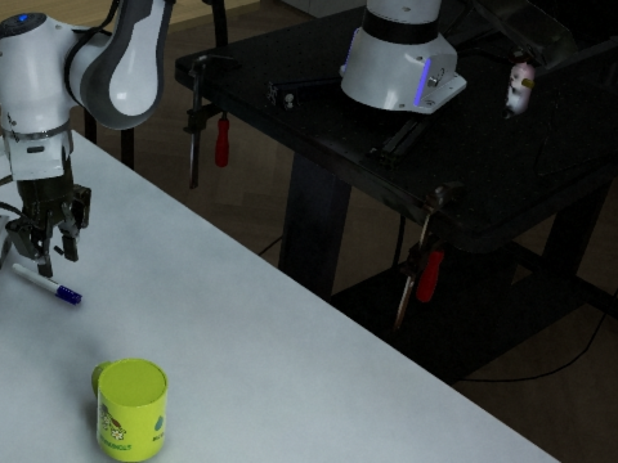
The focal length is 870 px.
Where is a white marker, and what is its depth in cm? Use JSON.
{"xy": [32, 275], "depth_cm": 133.9}
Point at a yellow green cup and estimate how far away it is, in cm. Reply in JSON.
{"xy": [128, 401], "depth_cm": 102.8}
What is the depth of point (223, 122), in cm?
159.4
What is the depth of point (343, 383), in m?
1.216
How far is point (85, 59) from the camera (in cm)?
105.5
